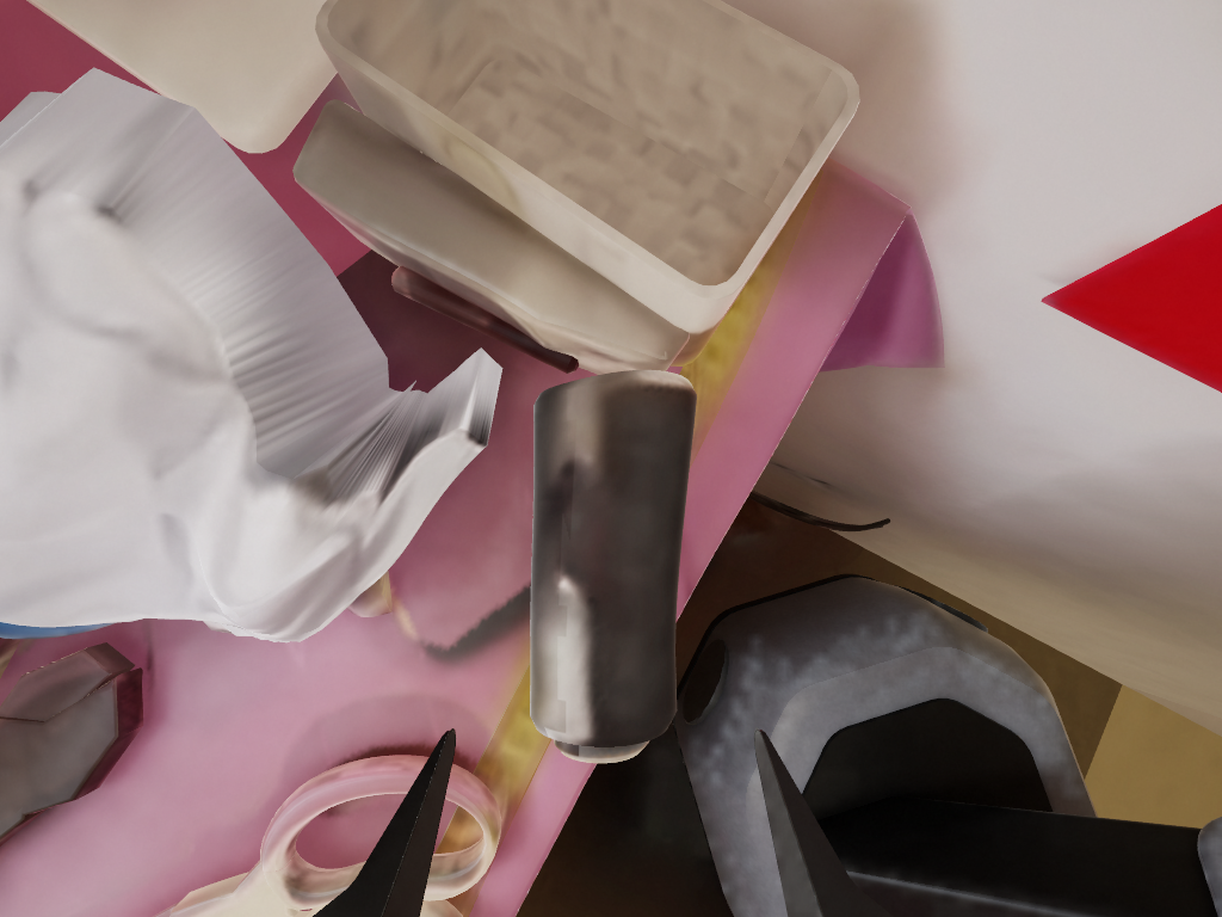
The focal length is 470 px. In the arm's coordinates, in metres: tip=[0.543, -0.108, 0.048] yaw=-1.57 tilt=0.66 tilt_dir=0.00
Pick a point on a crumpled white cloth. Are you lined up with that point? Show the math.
Crumpled white cloth: pixel (247, 448)
Spot straight below the gripper: (605, 694)
Error right in the image ≈ -0.080 m
Error up in the image ≈ 0.062 m
Image right, in the arm's axes = (cos(yaw), sin(yaw)) = (cos(-1.57), sin(-1.57)) = (0.001, -1.000)
Image up, in the arm's axes = (-sin(yaw), cos(yaw)) = (1.000, 0.001)
Move = error right × image right + error up × image up = -0.080 × (0.001, -1.000) + 0.062 × (1.000, 0.001) = (0.062, 0.080) m
Goal = tip + move = (0.543, -0.108) + (0.062, 0.080) = (0.605, -0.028) m
Length of the move = √(0.062² + 0.080²) = 0.101 m
Lined up (within 0.02 m)? 0.101 ≥ 0.02, so no
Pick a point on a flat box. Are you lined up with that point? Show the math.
Flat box: pixel (487, 274)
Spot straight below the gripper: (605, 694)
Error right in the image ≈ -0.036 m
Error up in the image ≈ 0.118 m
Image right, in the arm's axes = (cos(yaw), sin(yaw)) = (cos(-1.57), sin(-1.57)) = (0.001, -1.000)
Image up, in the arm's axes = (-sin(yaw), cos(yaw)) = (1.000, 0.001)
Move = error right × image right + error up × image up = -0.036 × (0.001, -1.000) + 0.118 × (1.000, 0.001) = (0.118, 0.036) m
Goal = tip + move = (0.543, -0.108) + (0.118, 0.036) = (0.661, -0.072) m
Length of the move = √(0.118² + 0.036²) = 0.123 m
Lined up (within 0.02 m)? 0.123 ≥ 0.02, so no
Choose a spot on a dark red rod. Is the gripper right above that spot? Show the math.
Dark red rod: pixel (431, 293)
Spot straight below the gripper: (605, 694)
Error right in the image ≈ -0.062 m
Error up in the image ≈ 0.124 m
Image right, in the arm's axes = (cos(yaw), sin(yaw)) = (cos(-1.57), sin(-1.57)) = (0.001, -1.000)
Image up, in the arm's axes = (-sin(yaw), cos(yaw)) = (1.000, 0.001)
Move = error right × image right + error up × image up = -0.062 × (0.001, -1.000) + 0.124 × (1.000, 0.001) = (0.124, 0.062) m
Goal = tip + move = (0.543, -0.108) + (0.124, 0.062) = (0.667, -0.046) m
Length of the move = √(0.124² + 0.062²) = 0.139 m
Lined up (within 0.02 m)? 0.139 ≥ 0.02, so no
